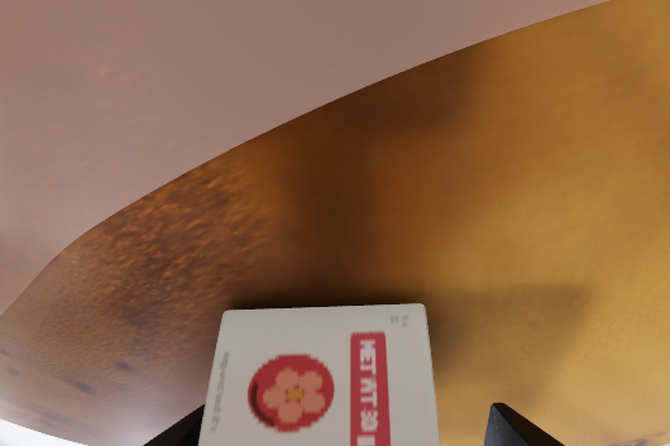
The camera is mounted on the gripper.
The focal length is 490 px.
Q1. Gripper fingertips — closer to the spot at pixel (463, 412) or the spot at pixel (20, 392)?
A1. the spot at pixel (463, 412)

Q2. State the distance between the gripper fingertips and the spot at pixel (120, 378).
A2. 7.0 centimetres

